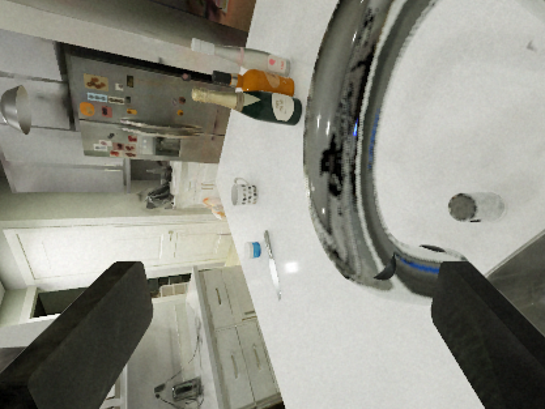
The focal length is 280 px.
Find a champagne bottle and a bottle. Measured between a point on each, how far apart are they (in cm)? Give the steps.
Champagne bottle: pixel (259, 101), depth ~ 79.0 cm
Bottle: pixel (242, 59), depth ~ 84.7 cm
Offset across the image ~ 16.0 cm
Depth offset = 84.7 - 79.0 = 5.7 cm
Total distance = sqrt(offset across the image**2 + depth offset**2) = sqrt(16.0**2 + 5.7**2) = 17.0 cm
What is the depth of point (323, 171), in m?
0.12
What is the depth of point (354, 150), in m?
0.12
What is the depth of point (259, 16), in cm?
114.0
